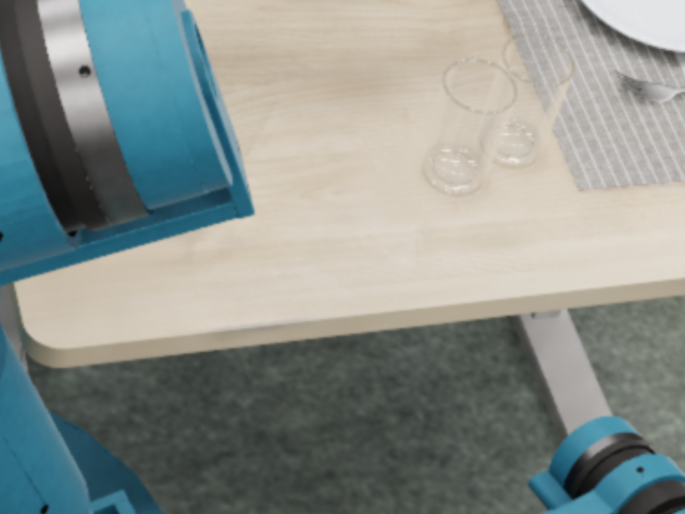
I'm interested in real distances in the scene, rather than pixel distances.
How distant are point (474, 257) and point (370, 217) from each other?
93mm

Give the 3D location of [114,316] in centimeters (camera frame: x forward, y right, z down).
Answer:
(164.3, -17.7, 4.6)

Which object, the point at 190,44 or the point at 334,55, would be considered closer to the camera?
the point at 190,44

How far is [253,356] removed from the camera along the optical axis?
7.884 ft

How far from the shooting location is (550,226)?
1.785 m

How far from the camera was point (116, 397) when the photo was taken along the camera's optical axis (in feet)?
7.657

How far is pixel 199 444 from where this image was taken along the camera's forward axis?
2312 mm

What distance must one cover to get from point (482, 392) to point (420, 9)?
0.631 m

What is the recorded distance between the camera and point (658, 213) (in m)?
1.817

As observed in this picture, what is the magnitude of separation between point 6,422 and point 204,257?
828 mm

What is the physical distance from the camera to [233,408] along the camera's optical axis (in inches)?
92.57

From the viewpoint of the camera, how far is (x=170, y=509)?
2252 mm

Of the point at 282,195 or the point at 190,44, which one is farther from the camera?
the point at 282,195

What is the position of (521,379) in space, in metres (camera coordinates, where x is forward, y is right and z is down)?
(2.448, 0.209, 0.143)

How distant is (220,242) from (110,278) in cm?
9.8

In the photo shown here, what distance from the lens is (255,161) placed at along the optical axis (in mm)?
1774

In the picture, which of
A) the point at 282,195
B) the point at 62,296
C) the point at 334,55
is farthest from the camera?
the point at 334,55
